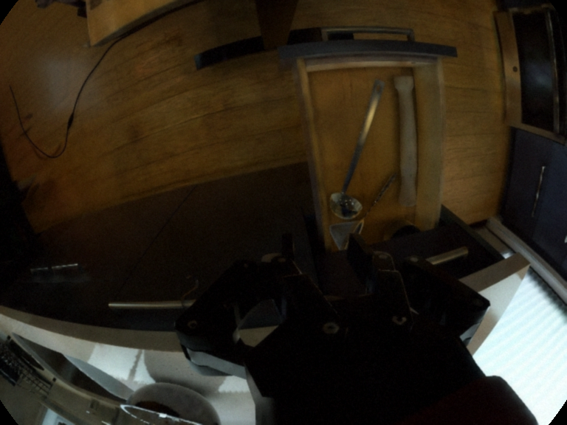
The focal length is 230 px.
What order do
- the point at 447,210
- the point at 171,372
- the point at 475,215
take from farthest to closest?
1. the point at 475,215
2. the point at 447,210
3. the point at 171,372

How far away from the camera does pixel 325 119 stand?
422mm

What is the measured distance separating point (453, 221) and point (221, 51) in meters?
0.887

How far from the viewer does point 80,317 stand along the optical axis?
330 millimetres

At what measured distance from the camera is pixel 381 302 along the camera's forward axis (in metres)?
0.082

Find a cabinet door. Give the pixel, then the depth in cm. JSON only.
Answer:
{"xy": [120, 238], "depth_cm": 63.7}

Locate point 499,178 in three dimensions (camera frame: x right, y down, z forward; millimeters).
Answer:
(1519, -242, 1140)

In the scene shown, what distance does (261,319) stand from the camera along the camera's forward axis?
306 mm

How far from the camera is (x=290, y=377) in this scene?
0.057 meters

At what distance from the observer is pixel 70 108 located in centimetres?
83.5

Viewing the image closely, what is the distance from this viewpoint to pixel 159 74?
33.05 inches

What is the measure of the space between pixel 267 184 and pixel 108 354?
672mm

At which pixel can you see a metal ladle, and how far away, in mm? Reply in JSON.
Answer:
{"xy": [337, 200], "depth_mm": 497}

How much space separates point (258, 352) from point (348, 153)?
17.45 inches

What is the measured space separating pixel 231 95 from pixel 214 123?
0.148 m

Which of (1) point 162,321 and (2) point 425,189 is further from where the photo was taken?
(2) point 425,189

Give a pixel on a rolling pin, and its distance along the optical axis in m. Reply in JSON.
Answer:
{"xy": [407, 143], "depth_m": 0.411}

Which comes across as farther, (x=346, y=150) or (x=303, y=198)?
(x=303, y=198)

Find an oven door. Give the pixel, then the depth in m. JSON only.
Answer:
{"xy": [522, 113], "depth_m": 0.745}

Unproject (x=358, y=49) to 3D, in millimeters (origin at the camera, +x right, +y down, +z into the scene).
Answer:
(108, -234, 269)

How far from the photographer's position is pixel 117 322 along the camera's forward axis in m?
0.319
